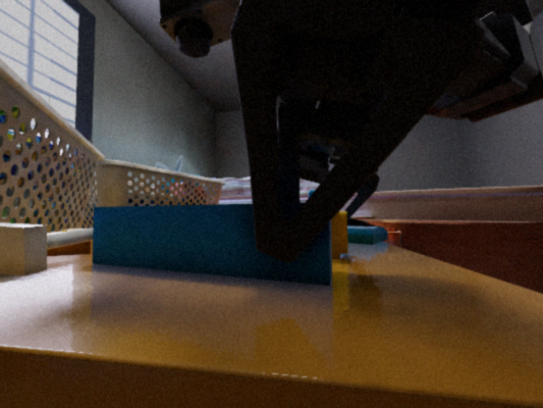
How far is the surface at (72, 292) from me, looking through this camera? Use a full sentence.
The range from the camera to the surface at (72, 292) is 0.08 meters.
How far is the surface at (521, 297) from me, looking through this camera? Use a full sentence.
The range from the camera to the surface at (521, 297) is 0.09 meters.
How far is the surface at (217, 35) from me, looking through this camera? Use a full sentence.
The range from the camera to the surface at (217, 35) is 0.13 meters.
How far is the surface at (378, 93) from me, looking through this camera? Use a full sentence.
The range from the camera to the surface at (378, 93) is 0.07 meters.
How far is the surface at (22, 128) from me, looking through this camera? Use a full sentence.
The range from the camera to the surface at (22, 128) is 0.21 meters.
How far is the surface at (434, 9) from me, looking through this camera? Use a full sentence.
The range from the camera to the surface at (434, 9) is 0.07 meters.
please estimate depth for the surface at (372, 131)
Use a full sentence.
Measured from the camera, the surface at (372, 131) is 0.07 meters away.
